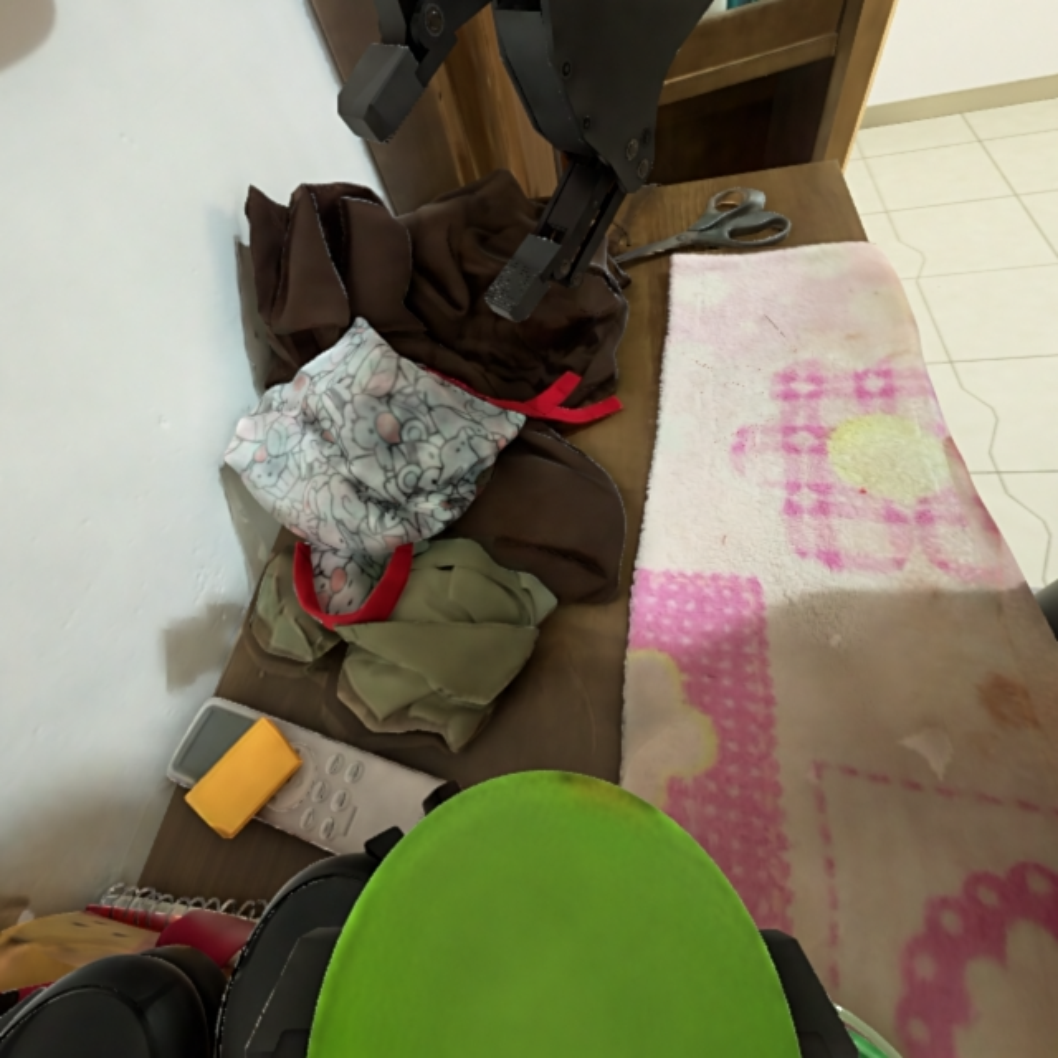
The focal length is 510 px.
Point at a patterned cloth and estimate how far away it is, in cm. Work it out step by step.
Location: (369, 496)
Edge pixels: (324, 352), (466, 509)
Apparent size = √((466 - 324)² + (509 - 352)²) = 212 px
Actual size ≈ 13.1 cm
Depth = focal length · actual size / apparent size = 510 · 13.1 / 212 = 31.5 cm
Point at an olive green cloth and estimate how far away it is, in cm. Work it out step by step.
Location: (450, 609)
Edge pixels: (344, 704), (440, 540)
Apparent size = √((440 - 344)² + (704 - 540)²) = 190 px
Actual size ≈ 10.7 cm
Depth = focal length · actual size / apparent size = 510 · 10.7 / 190 = 28.7 cm
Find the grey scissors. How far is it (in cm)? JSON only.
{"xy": [734, 223], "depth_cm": 44.0}
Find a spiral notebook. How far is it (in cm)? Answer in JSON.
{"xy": [126, 908], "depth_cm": 24.4}
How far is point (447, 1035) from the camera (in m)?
0.068
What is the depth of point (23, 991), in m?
0.187
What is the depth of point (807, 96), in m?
0.559
